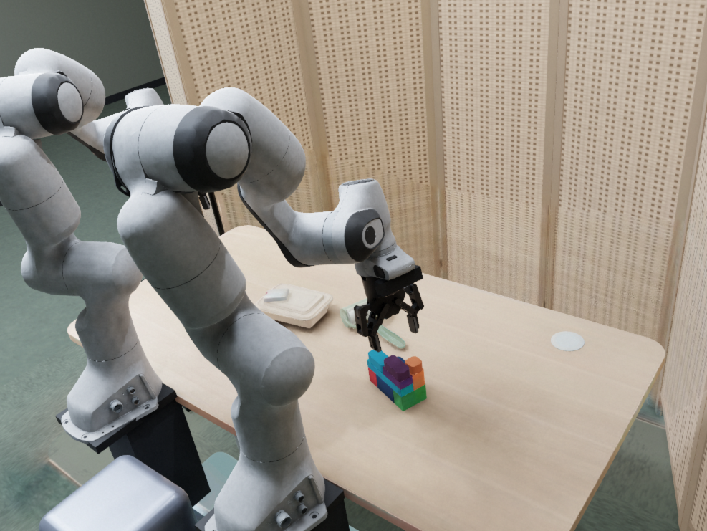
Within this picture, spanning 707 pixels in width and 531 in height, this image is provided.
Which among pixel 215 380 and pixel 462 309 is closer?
pixel 215 380

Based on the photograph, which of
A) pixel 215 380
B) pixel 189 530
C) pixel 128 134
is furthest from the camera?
pixel 215 380

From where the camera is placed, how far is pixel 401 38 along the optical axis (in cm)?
231.2

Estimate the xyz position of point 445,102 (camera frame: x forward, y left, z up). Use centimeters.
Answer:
(239.6, -34.3, 60.7)

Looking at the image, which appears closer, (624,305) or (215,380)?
(215,380)

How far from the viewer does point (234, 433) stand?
1.345 m

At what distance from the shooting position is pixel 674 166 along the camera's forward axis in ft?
6.022

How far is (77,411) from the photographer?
1.338m

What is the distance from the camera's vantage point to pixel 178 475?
1.525 metres

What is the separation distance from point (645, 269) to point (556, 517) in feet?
4.044

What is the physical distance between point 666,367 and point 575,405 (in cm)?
99.7

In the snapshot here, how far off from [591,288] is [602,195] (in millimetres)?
368

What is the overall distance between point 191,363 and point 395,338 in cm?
49.4

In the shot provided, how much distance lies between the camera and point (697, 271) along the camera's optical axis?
1713 millimetres

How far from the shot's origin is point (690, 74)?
5.566ft

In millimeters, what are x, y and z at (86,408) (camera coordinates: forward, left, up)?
(1327, 555, -296)

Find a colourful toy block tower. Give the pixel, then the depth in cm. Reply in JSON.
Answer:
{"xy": [392, 378], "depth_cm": 129.9}

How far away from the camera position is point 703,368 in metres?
1.626
